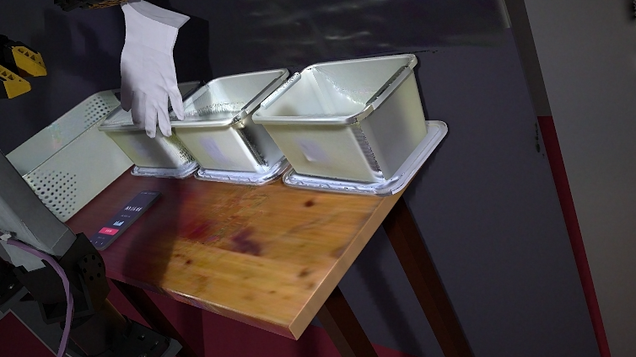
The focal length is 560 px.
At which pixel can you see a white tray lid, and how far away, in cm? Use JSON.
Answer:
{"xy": [345, 184], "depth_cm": 83.9}

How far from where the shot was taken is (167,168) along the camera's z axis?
46.61 inches

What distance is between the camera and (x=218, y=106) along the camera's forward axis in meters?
1.142

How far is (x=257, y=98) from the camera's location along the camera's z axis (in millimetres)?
931

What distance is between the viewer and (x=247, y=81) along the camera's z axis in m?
1.073

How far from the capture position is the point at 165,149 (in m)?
1.119

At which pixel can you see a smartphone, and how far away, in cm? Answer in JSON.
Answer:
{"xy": [108, 236], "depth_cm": 104.5}

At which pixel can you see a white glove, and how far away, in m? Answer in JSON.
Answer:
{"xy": [140, 83], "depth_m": 1.003}

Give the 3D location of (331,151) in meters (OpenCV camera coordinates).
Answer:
(0.020, -0.040, 0.815)

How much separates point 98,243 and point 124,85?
0.296 meters

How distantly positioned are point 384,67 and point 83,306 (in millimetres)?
532

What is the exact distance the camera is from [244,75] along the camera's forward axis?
107.0 cm

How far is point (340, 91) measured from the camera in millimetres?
941

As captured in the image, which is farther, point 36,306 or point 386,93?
point 36,306

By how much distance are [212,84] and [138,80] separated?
6.70 inches

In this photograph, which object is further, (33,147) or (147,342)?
(33,147)

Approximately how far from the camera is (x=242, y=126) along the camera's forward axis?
3.037ft

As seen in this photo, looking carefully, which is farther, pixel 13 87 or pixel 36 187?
pixel 36 187

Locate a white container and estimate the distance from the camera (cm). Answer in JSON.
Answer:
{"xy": [337, 113], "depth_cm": 97.7}

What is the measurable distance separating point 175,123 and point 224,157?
0.348 feet

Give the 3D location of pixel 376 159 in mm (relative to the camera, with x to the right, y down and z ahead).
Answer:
(81, -26, 776)
